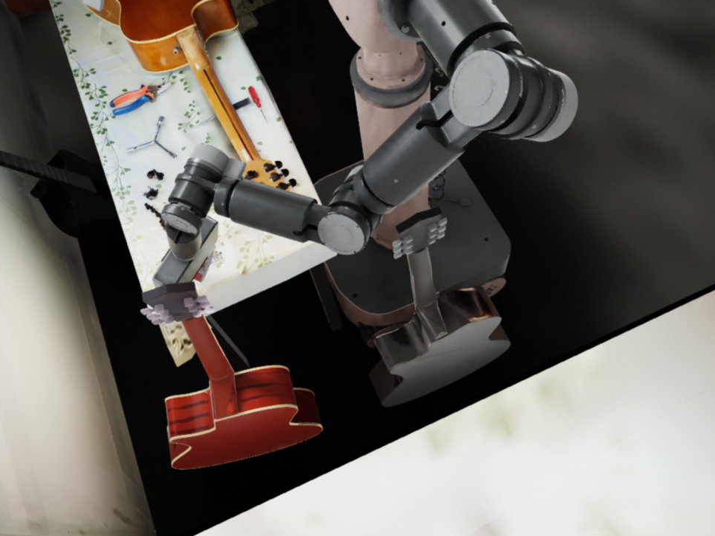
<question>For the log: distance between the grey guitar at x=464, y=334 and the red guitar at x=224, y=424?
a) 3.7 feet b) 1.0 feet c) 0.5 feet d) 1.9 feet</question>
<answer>d</answer>
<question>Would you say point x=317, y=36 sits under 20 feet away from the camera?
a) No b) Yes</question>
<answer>b</answer>
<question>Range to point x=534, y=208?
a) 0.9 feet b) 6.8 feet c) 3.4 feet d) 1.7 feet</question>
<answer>b</answer>
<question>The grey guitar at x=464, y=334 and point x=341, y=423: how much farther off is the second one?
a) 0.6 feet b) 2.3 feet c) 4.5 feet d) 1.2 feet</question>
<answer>d</answer>
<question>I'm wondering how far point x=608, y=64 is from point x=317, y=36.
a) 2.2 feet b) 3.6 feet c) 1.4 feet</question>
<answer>b</answer>
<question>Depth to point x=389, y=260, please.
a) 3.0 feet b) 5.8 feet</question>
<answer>b</answer>
